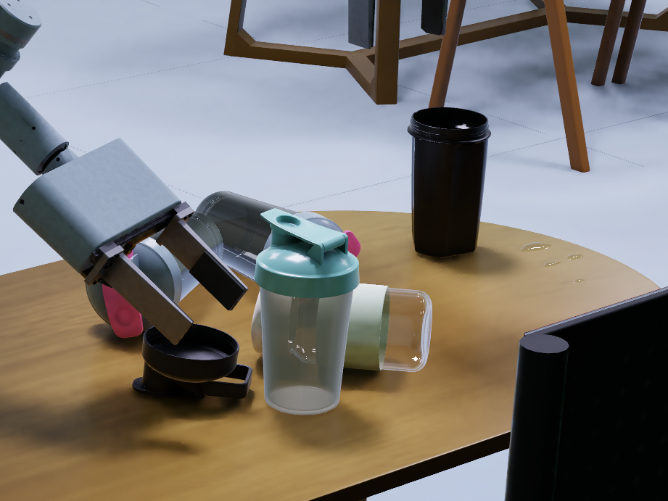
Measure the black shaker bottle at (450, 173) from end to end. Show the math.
Real size ≈ 15.8 cm
Opposite edges: (447, 107), (454, 255)
Apparent size = √((454 − 447)² + (255 − 107)²) = 148 px
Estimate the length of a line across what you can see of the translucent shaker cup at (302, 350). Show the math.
Real size ≈ 7.5 cm
Opposite edges: (262, 349), (345, 353)
Apparent size = √((345 − 262)² + (353 − 349)²) = 83 px
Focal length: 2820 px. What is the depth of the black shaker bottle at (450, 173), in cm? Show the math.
Distance from the camera = focal length × real size / apparent size = 2820 × 15.8 / 148 = 301.1 cm
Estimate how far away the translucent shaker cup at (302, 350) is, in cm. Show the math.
Distance from the camera = focal length × real size / apparent size = 2820 × 7.5 / 83 = 254.8 cm
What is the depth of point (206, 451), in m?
2.48
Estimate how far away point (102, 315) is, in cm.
273.0
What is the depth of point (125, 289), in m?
2.50
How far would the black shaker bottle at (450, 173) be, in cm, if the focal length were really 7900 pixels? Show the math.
Distance from the camera = focal length × real size / apparent size = 7900 × 15.8 / 148 = 843.4 cm
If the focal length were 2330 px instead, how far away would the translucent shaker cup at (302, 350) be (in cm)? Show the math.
Distance from the camera = focal length × real size / apparent size = 2330 × 7.5 / 83 = 210.5 cm
